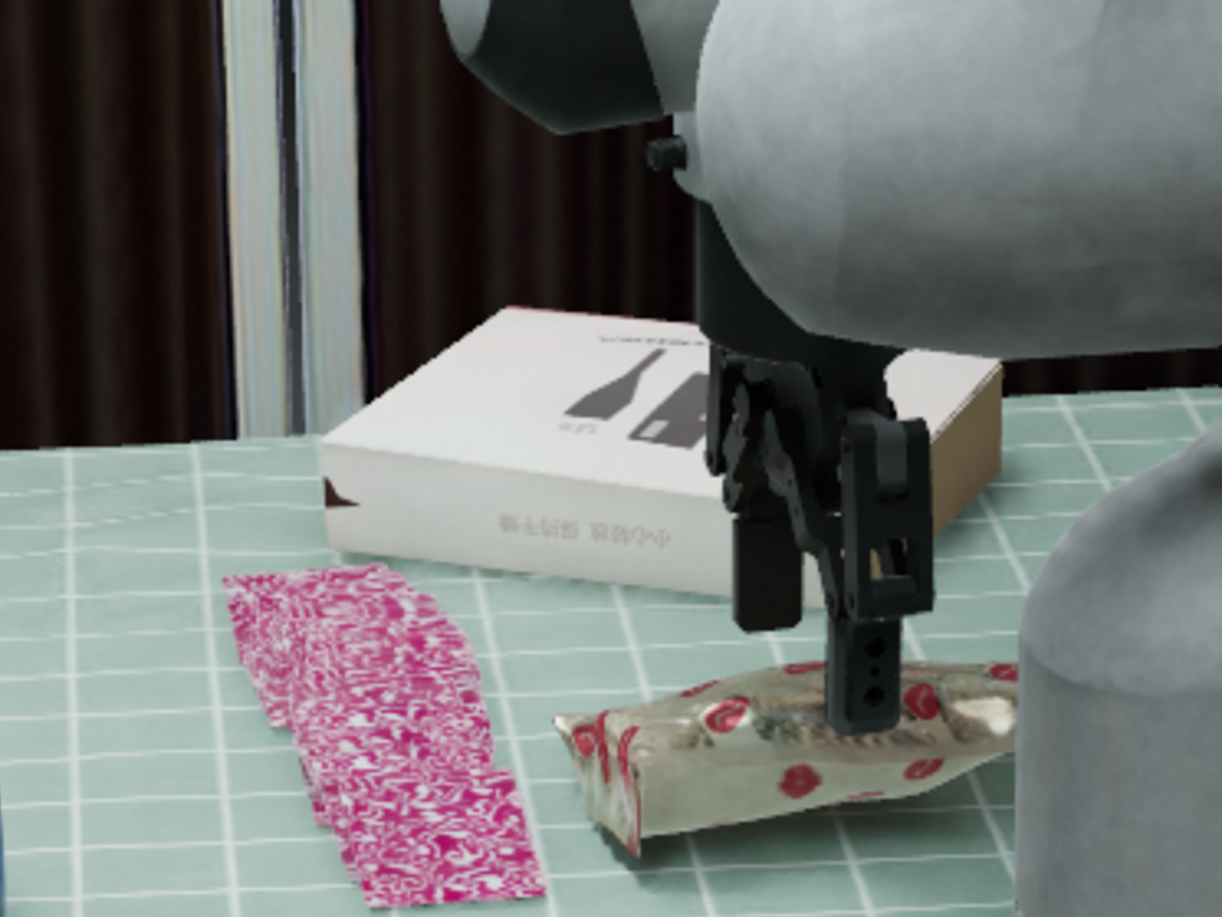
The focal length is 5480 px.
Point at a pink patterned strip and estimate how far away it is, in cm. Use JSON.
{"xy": [336, 672], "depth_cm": 182.2}
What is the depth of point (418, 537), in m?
1.952
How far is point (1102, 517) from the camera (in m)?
1.245
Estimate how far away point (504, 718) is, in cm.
181.1
